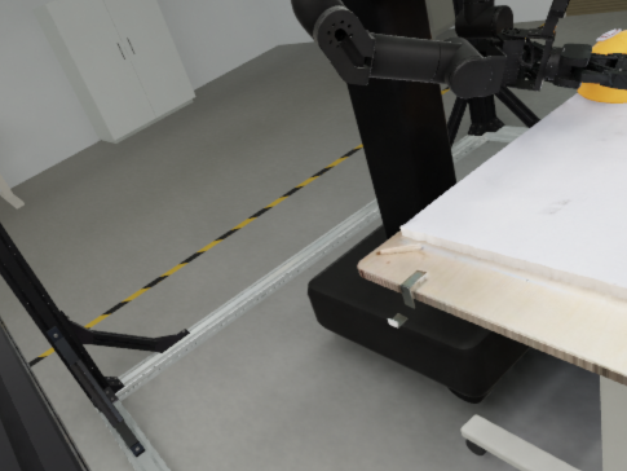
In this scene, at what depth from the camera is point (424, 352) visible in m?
1.398

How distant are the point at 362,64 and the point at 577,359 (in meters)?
0.602

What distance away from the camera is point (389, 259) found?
1.034 meters

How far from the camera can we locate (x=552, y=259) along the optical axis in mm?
873

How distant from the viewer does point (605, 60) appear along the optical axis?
1103mm

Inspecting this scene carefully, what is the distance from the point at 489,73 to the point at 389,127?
348 mm

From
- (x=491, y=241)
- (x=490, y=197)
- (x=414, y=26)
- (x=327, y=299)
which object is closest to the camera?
(x=491, y=241)

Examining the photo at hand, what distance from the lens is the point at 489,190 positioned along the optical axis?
109.5 cm

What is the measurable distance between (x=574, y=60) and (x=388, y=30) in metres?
0.380

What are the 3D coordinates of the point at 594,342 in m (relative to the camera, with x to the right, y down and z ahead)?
(0.355, 0.138, 0.749)

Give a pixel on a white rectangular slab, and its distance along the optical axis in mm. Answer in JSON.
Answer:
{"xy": [535, 205], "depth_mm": 1008}

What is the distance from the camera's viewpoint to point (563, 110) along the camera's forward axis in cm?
129.1

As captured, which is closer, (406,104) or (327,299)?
(406,104)

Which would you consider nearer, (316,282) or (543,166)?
(543,166)

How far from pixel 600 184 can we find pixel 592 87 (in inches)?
15.85

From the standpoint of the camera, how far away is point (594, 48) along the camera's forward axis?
4.267 ft

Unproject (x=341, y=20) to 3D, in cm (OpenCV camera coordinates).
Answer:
(4.5, -35.8, 99.5)

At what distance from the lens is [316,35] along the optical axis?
3.334 feet
